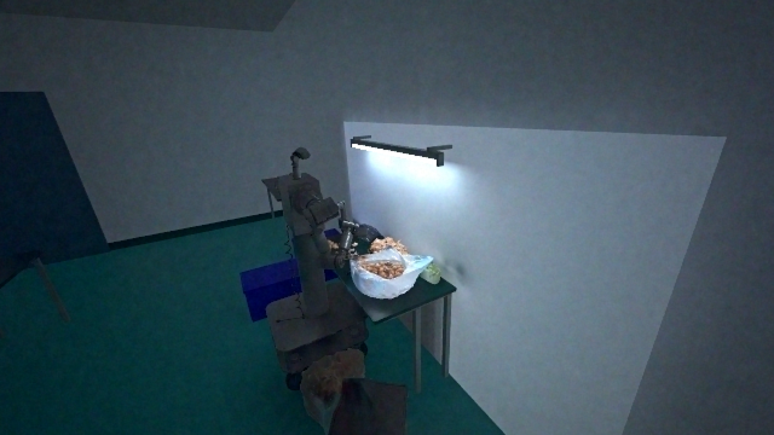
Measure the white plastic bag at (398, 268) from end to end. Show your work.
Actual size ≈ 45.6 cm
Endpoints: (354, 282), (432, 259)
Size in the image = √((432 − 354)² + (282 − 259)²) = 81 px
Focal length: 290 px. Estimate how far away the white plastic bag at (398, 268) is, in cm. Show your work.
Distance from the camera = focal length × actual size / size in the image = 290 × 45.6 / 81 = 163.3 cm
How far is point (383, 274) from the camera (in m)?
1.640
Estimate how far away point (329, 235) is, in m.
3.241
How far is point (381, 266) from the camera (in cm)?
175.7
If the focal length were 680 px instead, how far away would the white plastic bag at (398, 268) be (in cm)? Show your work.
Distance from the camera = focal length × actual size / size in the image = 680 × 45.6 / 81 = 382.8 cm
